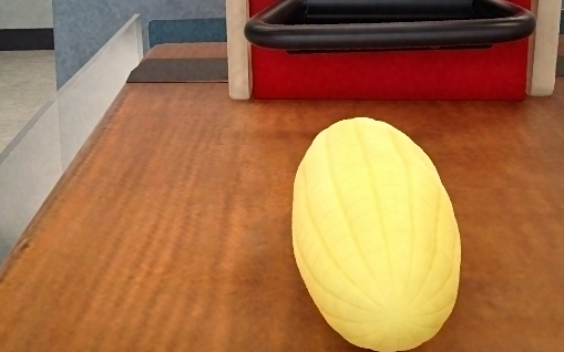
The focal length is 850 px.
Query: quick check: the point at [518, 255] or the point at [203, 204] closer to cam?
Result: the point at [518, 255]
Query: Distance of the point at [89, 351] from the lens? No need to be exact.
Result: about 17 centimetres
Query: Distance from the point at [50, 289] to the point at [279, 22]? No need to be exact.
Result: about 15 centimetres
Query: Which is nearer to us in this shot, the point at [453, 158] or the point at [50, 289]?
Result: the point at [50, 289]
